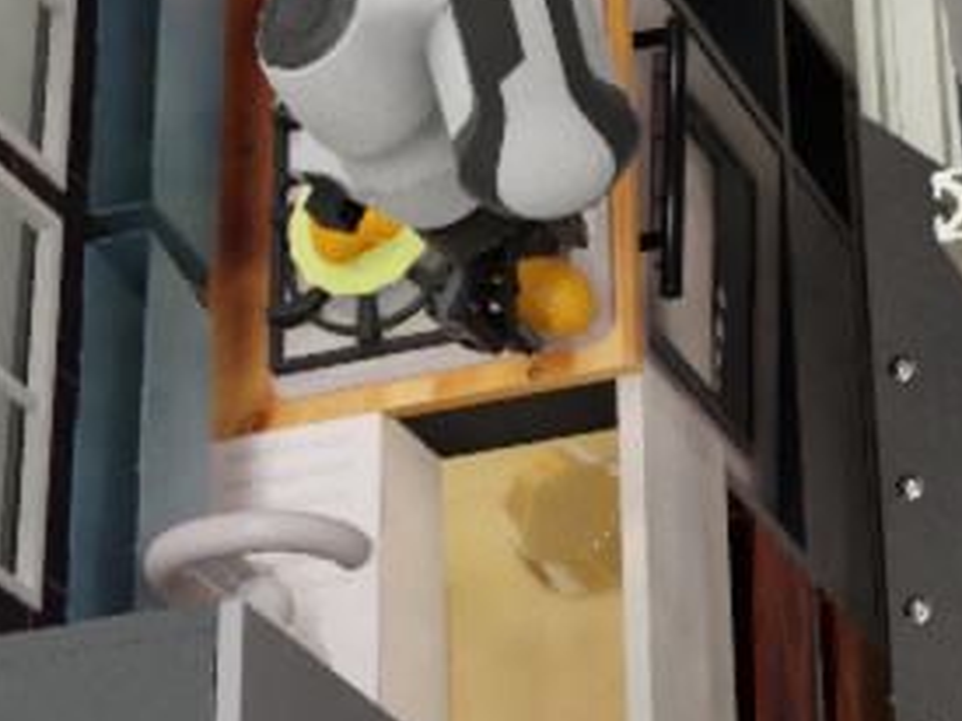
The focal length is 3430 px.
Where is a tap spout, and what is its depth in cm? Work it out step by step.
Pixel: (313, 530)
Edge pixels: (143, 573), (359, 530)
Size in pixels = sqrt((359 - 143)^2 + (573 - 530)^2) = 220 px
Actual size: about 13.1 cm
Depth = focal length * actual size / size in pixels = 3430 * 13.1 / 220 = 204.2 cm
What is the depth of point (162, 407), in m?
2.103
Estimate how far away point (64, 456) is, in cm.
207.5
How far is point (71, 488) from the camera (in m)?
2.075
